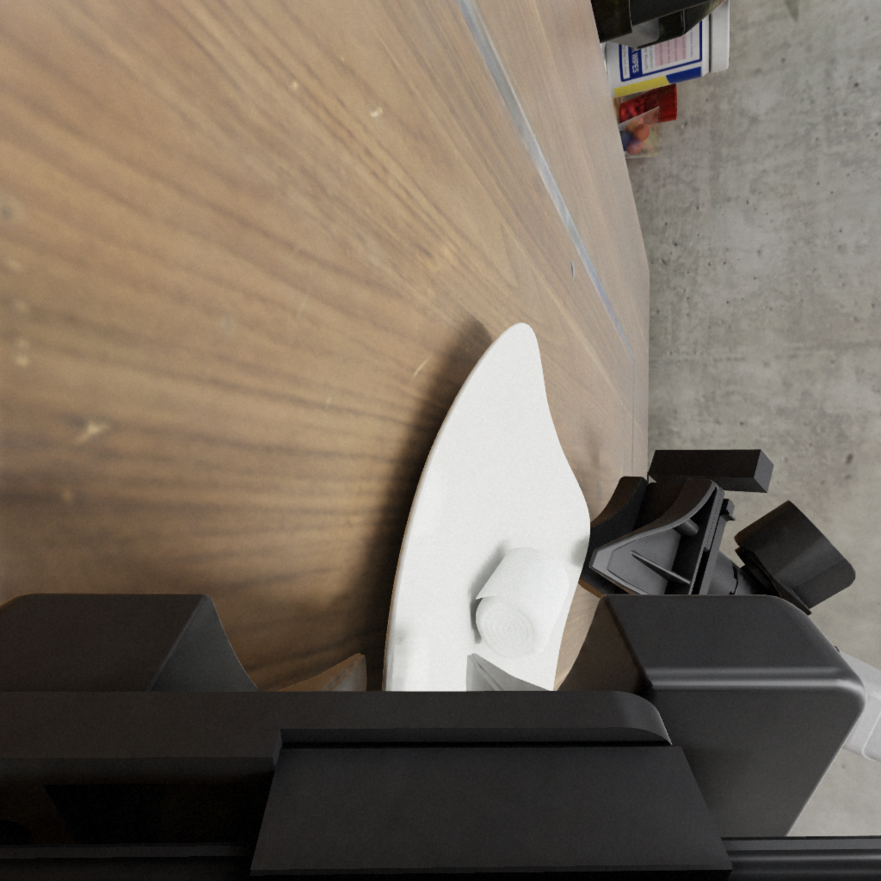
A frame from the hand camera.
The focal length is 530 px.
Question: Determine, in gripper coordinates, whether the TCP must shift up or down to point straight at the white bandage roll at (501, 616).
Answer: Down.

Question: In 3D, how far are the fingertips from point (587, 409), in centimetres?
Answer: Around 38.8 cm.

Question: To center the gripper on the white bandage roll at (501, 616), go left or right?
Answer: Right.

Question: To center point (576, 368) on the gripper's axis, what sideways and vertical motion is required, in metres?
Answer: Right by 0.131 m, down by 0.029 m.

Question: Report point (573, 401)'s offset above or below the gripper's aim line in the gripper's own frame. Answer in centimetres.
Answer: Down by 5.0 cm.

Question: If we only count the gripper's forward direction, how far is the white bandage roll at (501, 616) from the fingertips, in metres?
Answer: Around 0.061 m.

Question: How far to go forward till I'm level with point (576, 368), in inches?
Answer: Around 12.8 in.

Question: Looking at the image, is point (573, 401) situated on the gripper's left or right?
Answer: Right.

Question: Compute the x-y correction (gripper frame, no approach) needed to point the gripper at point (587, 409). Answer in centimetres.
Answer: Right by 15.2 cm, down by 7.8 cm.

